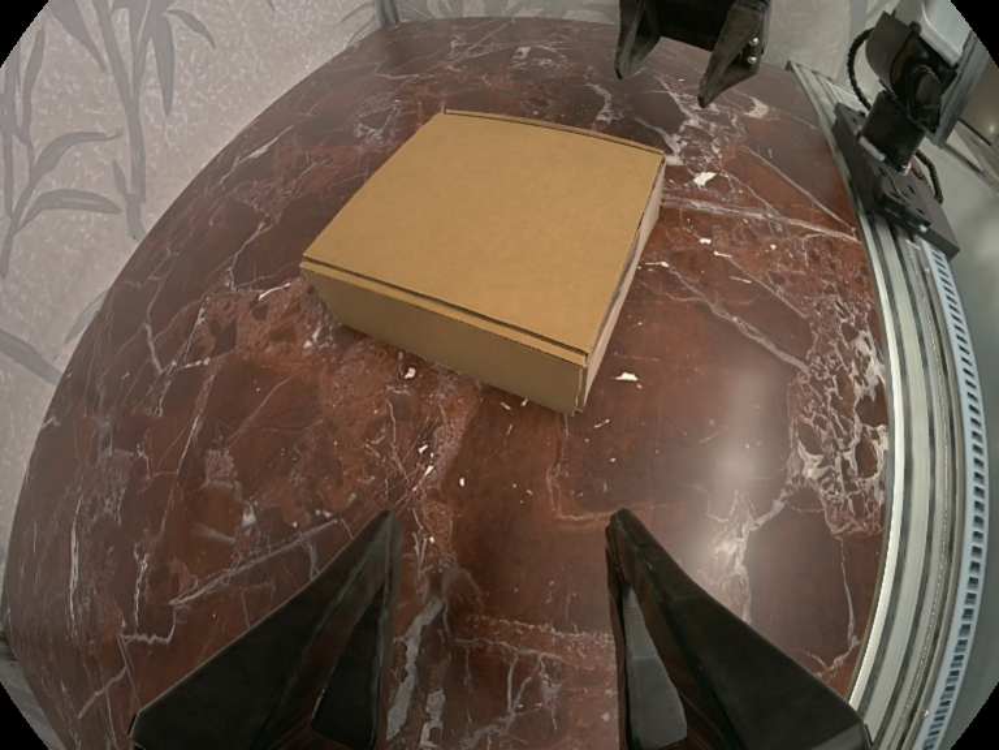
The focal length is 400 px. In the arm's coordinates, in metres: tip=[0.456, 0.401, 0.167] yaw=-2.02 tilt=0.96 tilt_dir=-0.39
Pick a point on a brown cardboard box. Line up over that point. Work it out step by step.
Brown cardboard box: pixel (502, 287)
Going straight down, the gripper lands at: (517, 541)
Error right in the image ≈ -0.003 m
Error up in the image ≈ 0.098 m
Image right, in the arm's axes = (cos(yaw), sin(yaw)) = (cos(-2.02), sin(-2.02)) = (-0.434, -0.901)
Image up, in the arm's axes = (-sin(yaw), cos(yaw)) = (0.901, -0.434)
Move = error right * image right + error up * image up = -0.003 * (-0.434, -0.901) + 0.098 * (0.901, -0.434) = (0.090, -0.040) m
New position = tip + move = (0.456, 0.401) + (0.090, -0.040) = (0.546, 0.361) m
Length of the move = sqrt(0.090^2 + (-0.040)^2) = 0.098 m
Lined up before the move (within 0.02 m)? 0.098 >= 0.02, so no
